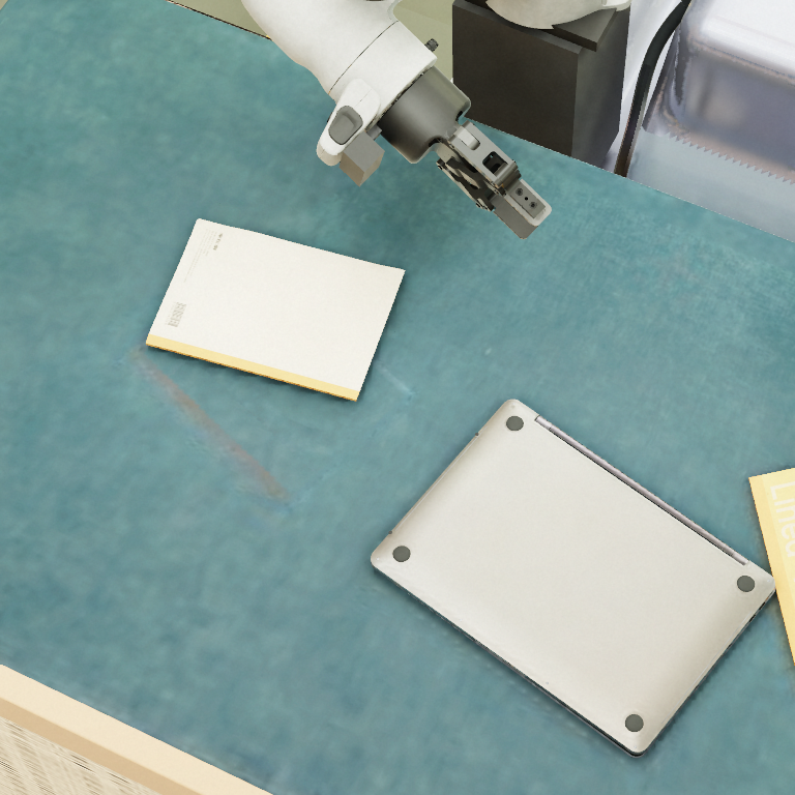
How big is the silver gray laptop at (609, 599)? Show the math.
Real size ≈ 30.3 cm
Edges: (440, 475), (710, 673)
Size in pixels = √((710 − 440)² + (673 − 475)²) = 335 px
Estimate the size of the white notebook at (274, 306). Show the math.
Real size ≈ 20.8 cm
Edges: (171, 279), (380, 335)
Size in pixels = √((380 − 171)² + (335 − 279)²) = 216 px
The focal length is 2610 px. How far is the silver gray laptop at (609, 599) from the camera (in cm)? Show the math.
Depth = focal length × real size ÷ size in pixels = 2610 × 30.3 ÷ 335 = 236.1 cm
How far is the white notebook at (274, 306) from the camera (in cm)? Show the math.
Depth = focal length × real size ÷ size in pixels = 2610 × 20.8 ÷ 216 = 251.3 cm
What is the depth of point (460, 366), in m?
2.438
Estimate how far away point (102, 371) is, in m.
2.445
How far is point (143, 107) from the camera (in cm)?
258.1
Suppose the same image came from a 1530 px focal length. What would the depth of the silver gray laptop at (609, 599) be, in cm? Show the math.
Depth = focal length × real size ÷ size in pixels = 1530 × 30.3 ÷ 335 = 138.4 cm
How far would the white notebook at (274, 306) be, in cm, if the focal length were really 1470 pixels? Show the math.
Depth = focal length × real size ÷ size in pixels = 1470 × 20.8 ÷ 216 = 141.6 cm
